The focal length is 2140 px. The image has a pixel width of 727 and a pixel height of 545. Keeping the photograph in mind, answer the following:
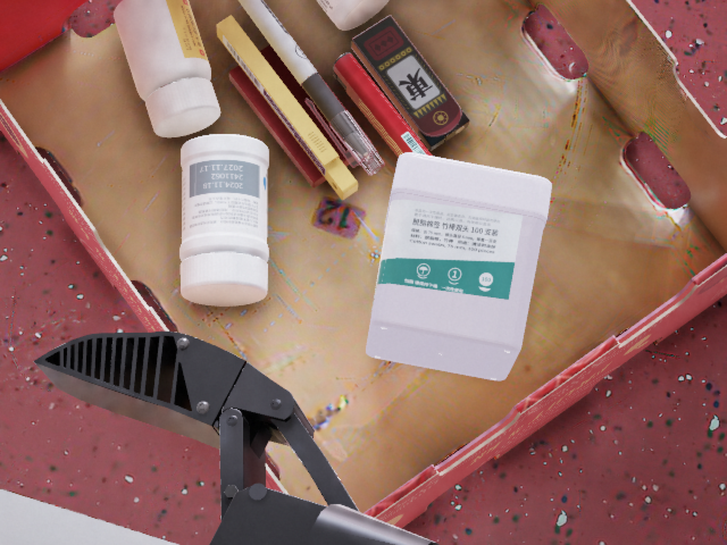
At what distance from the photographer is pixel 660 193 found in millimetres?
1026

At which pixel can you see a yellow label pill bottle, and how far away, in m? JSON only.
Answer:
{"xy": [172, 43], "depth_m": 0.994}

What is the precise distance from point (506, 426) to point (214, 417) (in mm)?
303

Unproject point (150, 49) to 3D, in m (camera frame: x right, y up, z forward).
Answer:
(-0.099, 0.104, 0.994)

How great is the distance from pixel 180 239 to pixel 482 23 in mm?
183

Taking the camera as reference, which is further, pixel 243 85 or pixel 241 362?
pixel 243 85

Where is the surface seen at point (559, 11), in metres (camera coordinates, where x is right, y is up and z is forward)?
(0.094, 0.125, 1.023)

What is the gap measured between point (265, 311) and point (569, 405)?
0.148m

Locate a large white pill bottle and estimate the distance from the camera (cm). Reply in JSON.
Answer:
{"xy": [228, 200], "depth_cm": 96.9}

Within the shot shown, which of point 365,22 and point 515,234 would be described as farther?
point 365,22

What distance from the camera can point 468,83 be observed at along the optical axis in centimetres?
103.4

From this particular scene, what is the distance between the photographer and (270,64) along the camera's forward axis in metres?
1.021

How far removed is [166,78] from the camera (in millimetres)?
991

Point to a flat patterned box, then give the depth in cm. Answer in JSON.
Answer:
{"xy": [432, 102], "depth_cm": 101.9}

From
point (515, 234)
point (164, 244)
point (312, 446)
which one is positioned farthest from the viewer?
point (164, 244)

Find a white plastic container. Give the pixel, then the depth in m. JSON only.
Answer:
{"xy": [470, 308], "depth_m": 0.929}

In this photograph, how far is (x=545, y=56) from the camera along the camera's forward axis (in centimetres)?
104.4

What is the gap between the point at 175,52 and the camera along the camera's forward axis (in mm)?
993

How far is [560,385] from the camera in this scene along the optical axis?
899mm

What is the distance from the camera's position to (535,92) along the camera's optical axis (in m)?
1.035

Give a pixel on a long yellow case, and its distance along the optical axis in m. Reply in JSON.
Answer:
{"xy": [242, 50], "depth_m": 1.006}

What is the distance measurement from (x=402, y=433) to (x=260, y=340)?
7.9cm
